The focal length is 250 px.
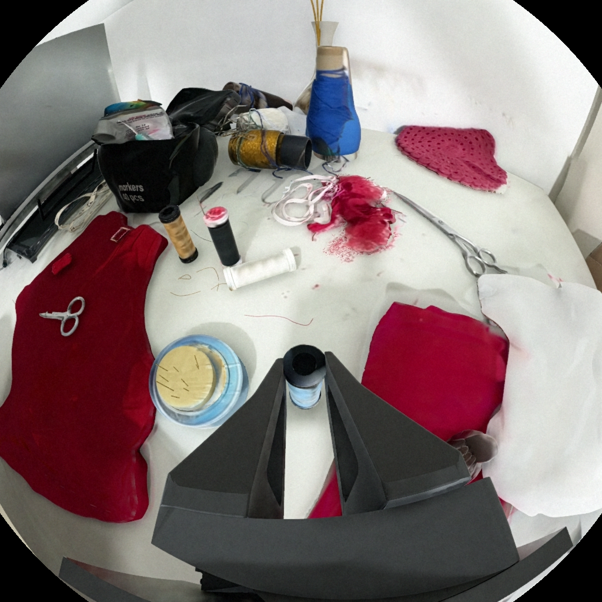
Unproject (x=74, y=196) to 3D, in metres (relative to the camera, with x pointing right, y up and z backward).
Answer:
(-0.475, 0.219, -0.349)

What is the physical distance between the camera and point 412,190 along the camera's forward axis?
0.286 meters

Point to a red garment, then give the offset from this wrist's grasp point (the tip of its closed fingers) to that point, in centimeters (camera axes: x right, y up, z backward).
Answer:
[56,420], offset (-19.7, -6.6, -0.5)

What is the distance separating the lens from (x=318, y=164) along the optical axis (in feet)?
1.051

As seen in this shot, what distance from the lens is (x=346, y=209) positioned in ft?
0.799

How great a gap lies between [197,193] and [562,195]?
70.7cm

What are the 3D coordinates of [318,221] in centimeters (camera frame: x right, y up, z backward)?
(1.7, 8.0, -24.6)

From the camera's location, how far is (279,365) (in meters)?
0.101

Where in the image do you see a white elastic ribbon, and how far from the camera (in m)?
(325, 218), 0.247 m

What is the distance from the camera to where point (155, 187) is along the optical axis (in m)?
0.247

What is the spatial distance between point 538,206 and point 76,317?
2.278 feet

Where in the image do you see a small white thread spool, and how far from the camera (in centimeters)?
[274,262], 19.8 centimeters

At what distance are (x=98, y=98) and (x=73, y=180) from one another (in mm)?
243

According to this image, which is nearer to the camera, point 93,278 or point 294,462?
point 294,462

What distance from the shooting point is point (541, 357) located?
0.370 ft

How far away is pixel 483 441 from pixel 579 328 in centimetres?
12.8

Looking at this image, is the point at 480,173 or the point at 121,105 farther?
the point at 480,173

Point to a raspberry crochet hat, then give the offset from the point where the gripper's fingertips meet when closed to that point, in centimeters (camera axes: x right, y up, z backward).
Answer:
[442,154], offset (23.6, 27.4, -21.7)

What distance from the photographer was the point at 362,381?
0.459 feet

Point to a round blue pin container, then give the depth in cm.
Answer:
[206, 400], 13.8 cm

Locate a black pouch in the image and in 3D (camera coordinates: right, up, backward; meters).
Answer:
(159, 184), at (-0.166, 0.136, -0.244)

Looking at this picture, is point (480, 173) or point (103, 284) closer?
point (103, 284)

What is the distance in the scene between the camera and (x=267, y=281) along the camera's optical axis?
0.690 feet
